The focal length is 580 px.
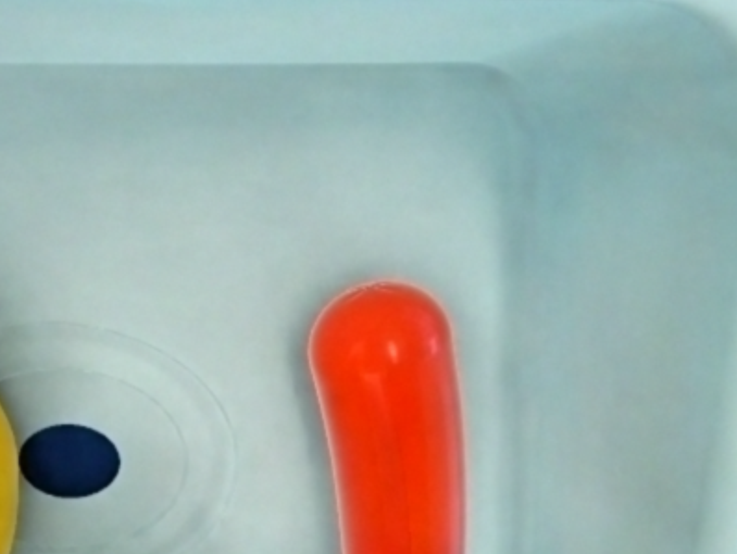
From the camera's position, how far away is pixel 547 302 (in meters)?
0.126

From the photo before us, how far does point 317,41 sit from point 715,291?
6.6cm

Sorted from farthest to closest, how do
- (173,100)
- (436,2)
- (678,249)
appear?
1. (173,100)
2. (678,249)
3. (436,2)

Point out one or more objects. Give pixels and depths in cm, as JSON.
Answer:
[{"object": "red sausage shaped toy", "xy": [413, 488], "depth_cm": 10.6}]

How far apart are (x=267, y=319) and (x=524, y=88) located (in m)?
0.069

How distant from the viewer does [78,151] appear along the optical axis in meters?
0.108

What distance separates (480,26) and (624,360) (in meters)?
0.063

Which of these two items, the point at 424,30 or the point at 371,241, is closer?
the point at 424,30

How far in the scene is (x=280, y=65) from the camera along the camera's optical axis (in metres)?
0.106

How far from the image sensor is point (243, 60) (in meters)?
0.100

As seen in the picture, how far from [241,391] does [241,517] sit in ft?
0.106

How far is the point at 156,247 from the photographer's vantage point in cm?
11.5

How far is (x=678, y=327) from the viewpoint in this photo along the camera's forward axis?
87 millimetres

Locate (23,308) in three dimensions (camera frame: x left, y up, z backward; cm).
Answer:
(6.3, -0.6, -11.4)

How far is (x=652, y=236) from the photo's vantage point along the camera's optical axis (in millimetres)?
90

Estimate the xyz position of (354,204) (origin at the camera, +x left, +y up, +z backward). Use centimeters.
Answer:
(0.2, 1.4, -11.8)

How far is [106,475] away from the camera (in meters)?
0.150

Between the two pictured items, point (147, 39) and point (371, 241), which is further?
point (371, 241)
